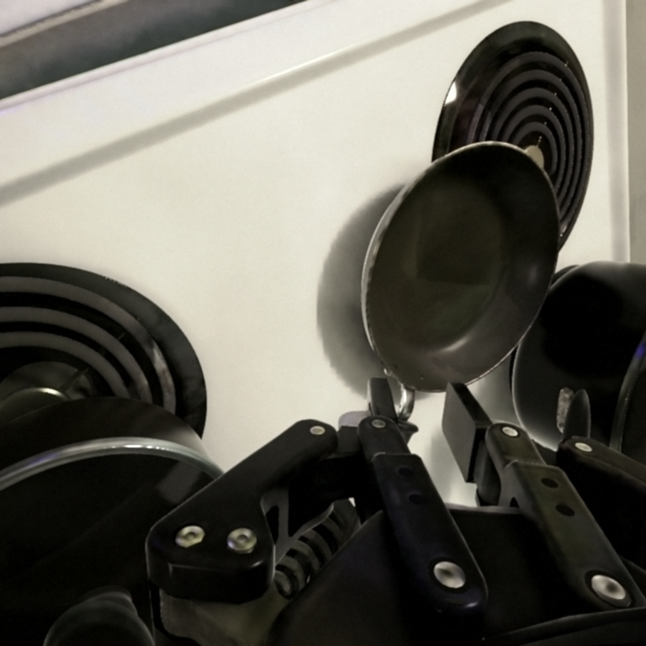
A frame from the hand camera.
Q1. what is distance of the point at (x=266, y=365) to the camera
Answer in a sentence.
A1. I'd say 30.2 centimetres.

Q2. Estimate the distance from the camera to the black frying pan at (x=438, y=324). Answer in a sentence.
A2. It's 37.7 centimetres away.

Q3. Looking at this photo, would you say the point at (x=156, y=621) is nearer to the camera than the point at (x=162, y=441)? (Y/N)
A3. Y

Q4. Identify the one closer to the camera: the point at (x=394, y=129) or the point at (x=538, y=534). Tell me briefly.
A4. The point at (x=538, y=534), it seems.

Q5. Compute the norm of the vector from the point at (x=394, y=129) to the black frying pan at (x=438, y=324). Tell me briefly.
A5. Roughly 16.9 centimetres.

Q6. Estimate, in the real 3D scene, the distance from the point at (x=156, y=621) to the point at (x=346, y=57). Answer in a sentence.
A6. I'd say 30.3 centimetres.

